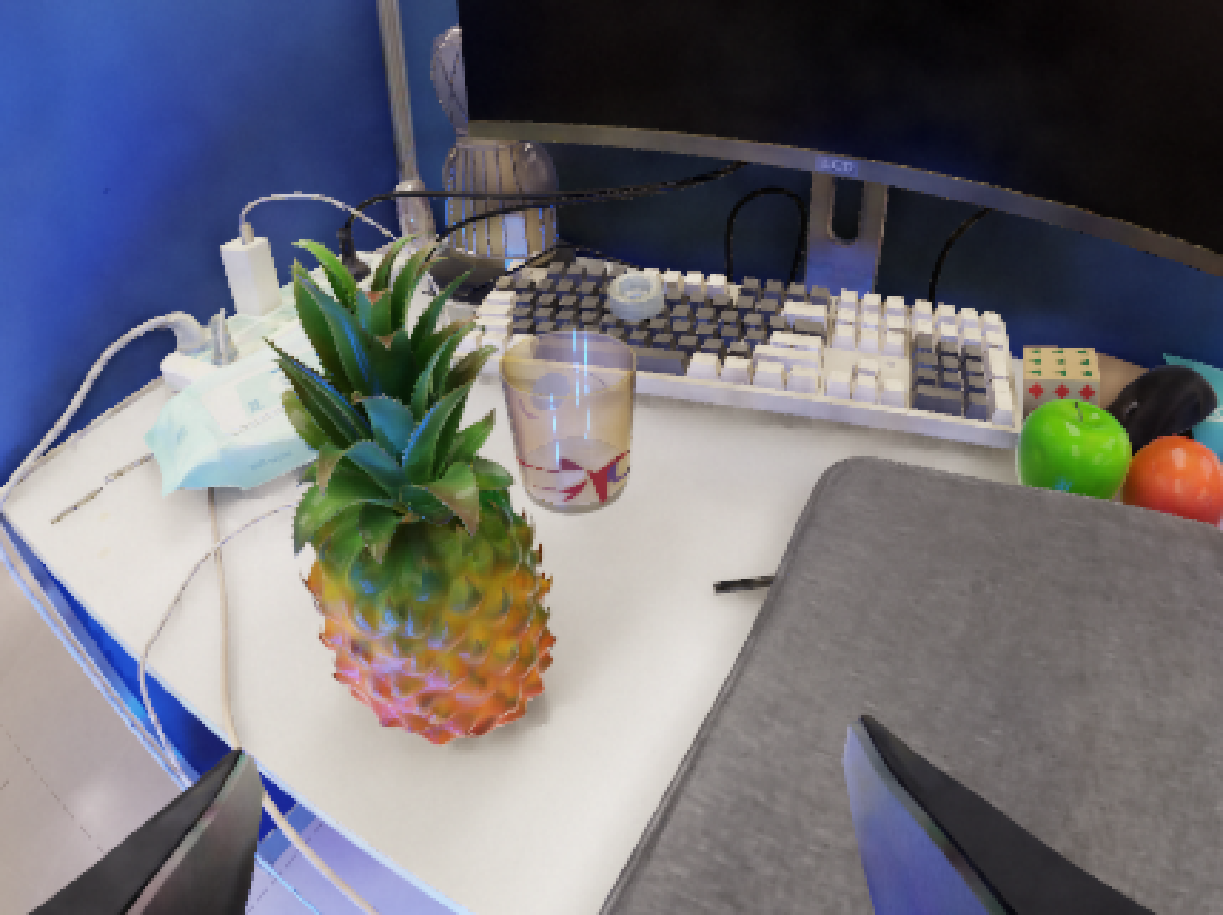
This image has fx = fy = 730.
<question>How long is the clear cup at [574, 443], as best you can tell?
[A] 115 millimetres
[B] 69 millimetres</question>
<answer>[A]</answer>
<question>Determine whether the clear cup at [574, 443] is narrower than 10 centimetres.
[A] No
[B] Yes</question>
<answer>[B]</answer>
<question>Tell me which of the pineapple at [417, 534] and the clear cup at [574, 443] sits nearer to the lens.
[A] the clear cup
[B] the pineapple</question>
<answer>[B]</answer>
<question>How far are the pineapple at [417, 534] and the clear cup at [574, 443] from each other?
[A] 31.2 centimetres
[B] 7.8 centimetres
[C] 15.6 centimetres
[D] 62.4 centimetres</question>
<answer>[C]</answer>
